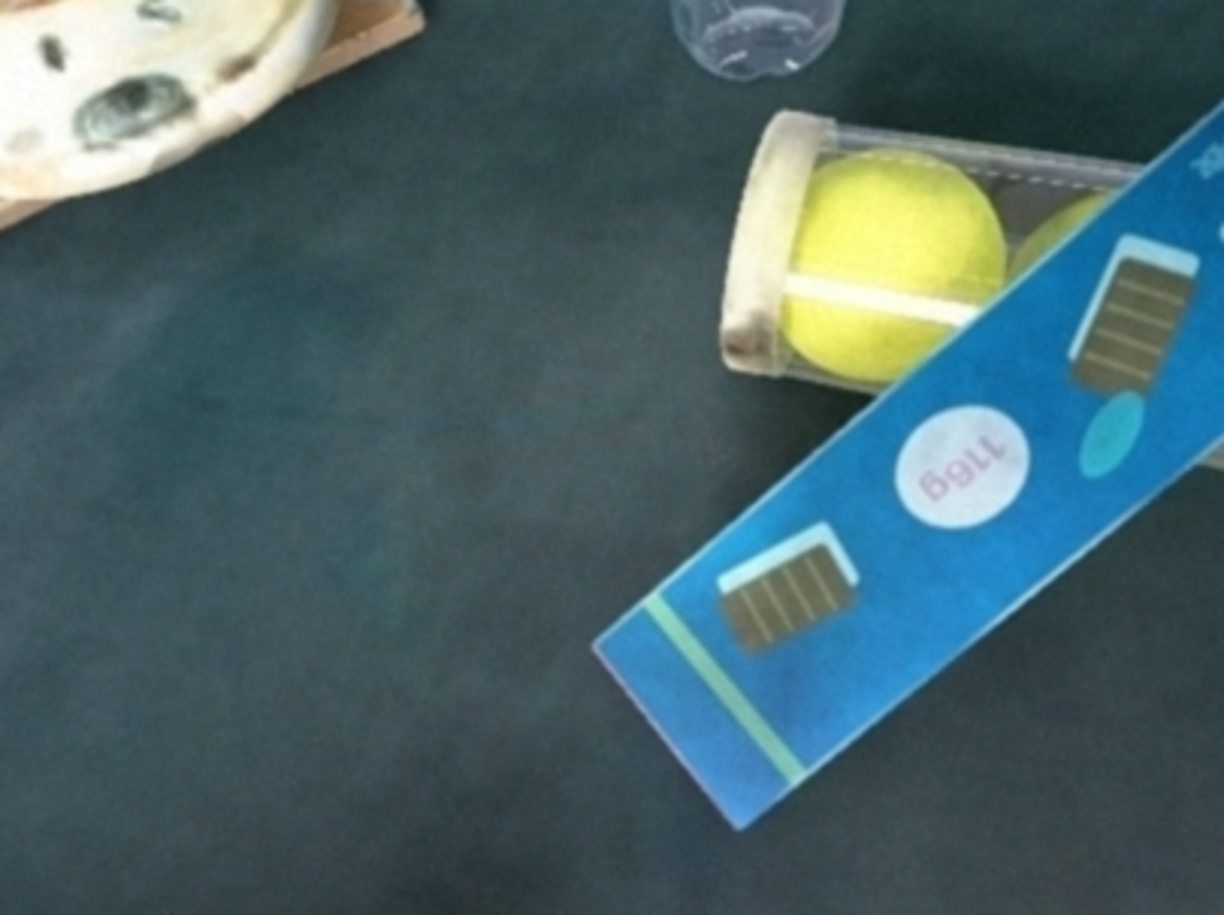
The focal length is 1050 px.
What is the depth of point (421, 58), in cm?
44.3
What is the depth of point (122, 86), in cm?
37.2
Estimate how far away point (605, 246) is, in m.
0.366
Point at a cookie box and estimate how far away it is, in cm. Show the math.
Pixel: (980, 472)
Edge pixels: (1018, 275), (1186, 470)
Size in pixels = sqrt((1186 - 1018)^2 + (470 - 275)^2) = 257 px
Actual size ≈ 4.7 cm
Depth = focal length * actual size / size in pixels = 1050 * 4.7 / 257 = 19.2 cm
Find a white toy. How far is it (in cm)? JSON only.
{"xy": [40, 16], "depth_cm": 37.3}
